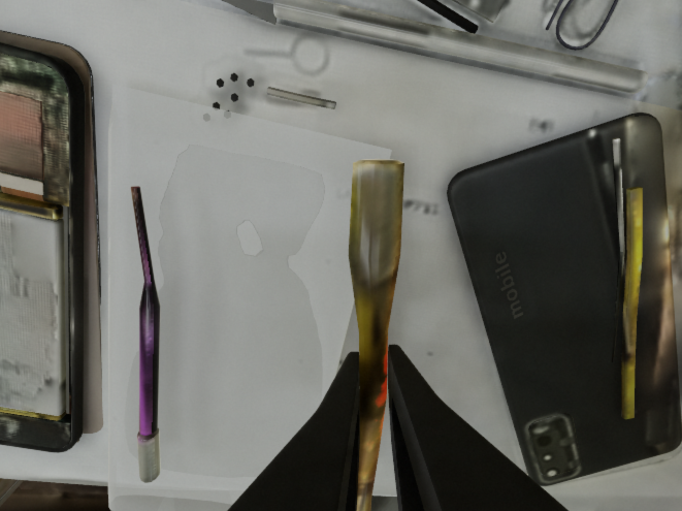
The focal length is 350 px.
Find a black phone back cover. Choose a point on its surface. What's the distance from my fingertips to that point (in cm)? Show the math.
Where the fingertips would meet: at (373, 367), depth ≈ 10.9 cm
Black phone back cover: at (549, 258), depth ≈ 13.4 cm
Forward = object depth − fingertip depth = 13.4 − 10.9 = 2.5 cm
Right of the fingertips ≈ 6.8 cm
Down from the fingertips ≈ -3.1 cm
Straight-line distance = √(forward² + right² + down²) = √(2.5² + 6.8² + (-3.1)²) = 7.9 cm
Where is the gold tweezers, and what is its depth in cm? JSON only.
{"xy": [378, 246], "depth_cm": 8.9}
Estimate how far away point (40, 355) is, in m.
0.136
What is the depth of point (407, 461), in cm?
8.6
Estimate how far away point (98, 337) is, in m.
0.143
